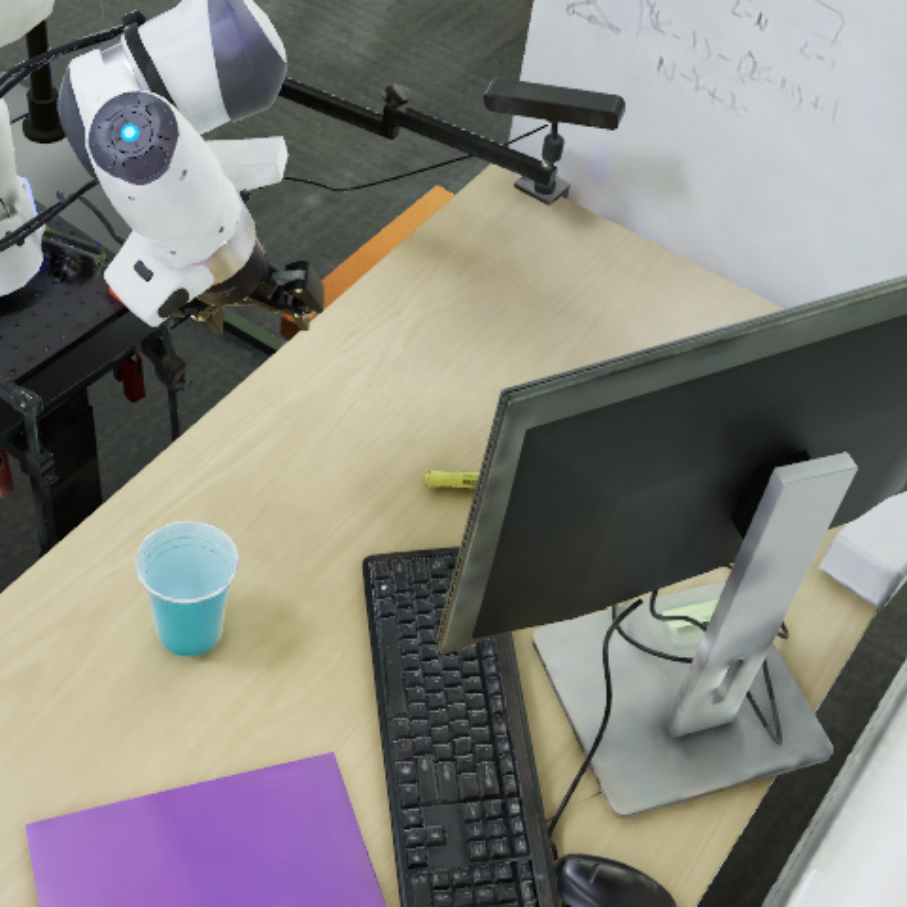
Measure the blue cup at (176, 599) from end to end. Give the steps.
Physical size ~ 13.2 cm
Endpoints: (165, 648), (196, 521)
Size in pixels = sqrt((196 - 165)**2 + (648 - 521)**2) = 131 px
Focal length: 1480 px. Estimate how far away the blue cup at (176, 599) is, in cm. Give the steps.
Depth = focal length * physical size / size in pixels = 1480 * 13.2 / 131 = 149.1 cm
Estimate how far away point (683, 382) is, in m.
1.11
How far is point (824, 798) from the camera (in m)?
2.22
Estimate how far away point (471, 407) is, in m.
1.73
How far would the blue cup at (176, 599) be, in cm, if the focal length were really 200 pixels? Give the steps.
Depth = focal length * physical size / size in pixels = 200 * 13.2 / 131 = 20.2 cm
